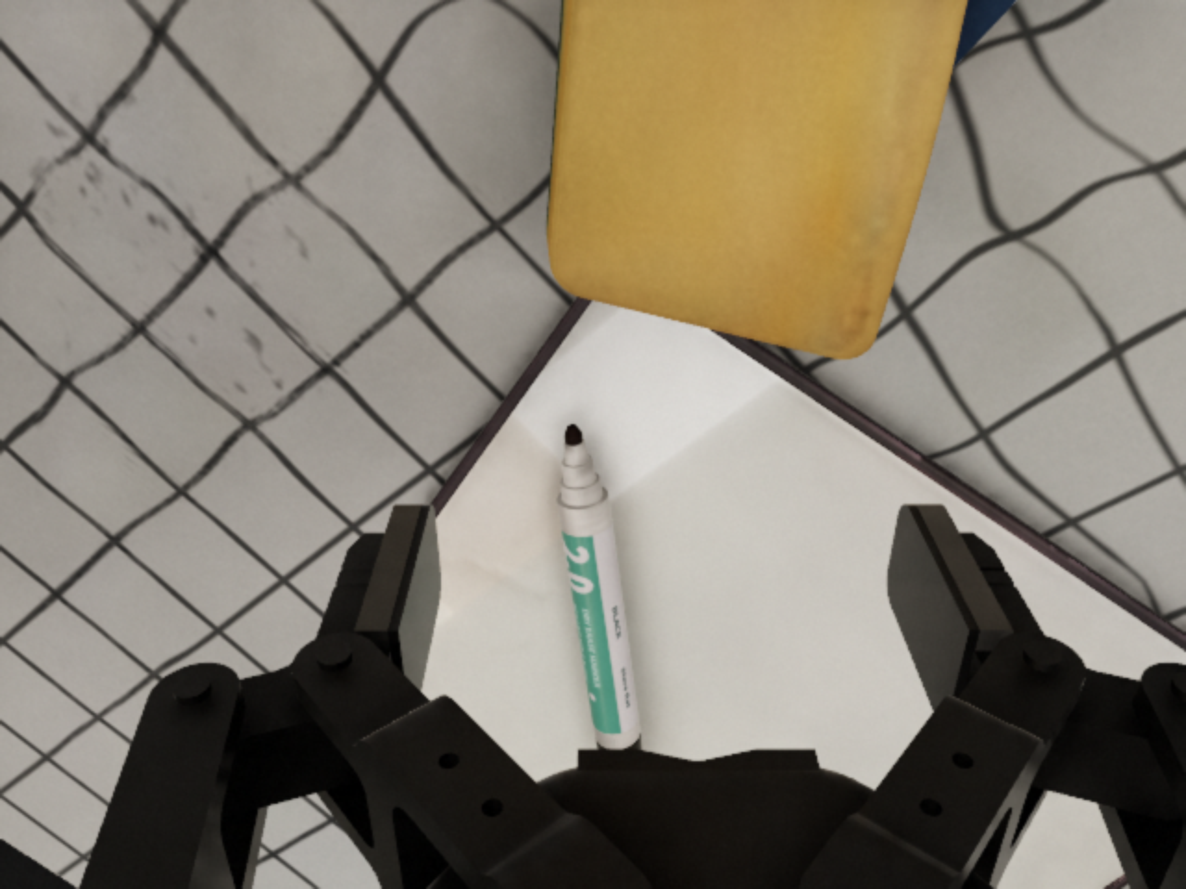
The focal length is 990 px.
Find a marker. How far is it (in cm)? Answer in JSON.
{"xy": [606, 676], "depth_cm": 33.9}
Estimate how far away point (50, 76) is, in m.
0.286
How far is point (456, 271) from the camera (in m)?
0.302
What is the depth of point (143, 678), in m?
0.391
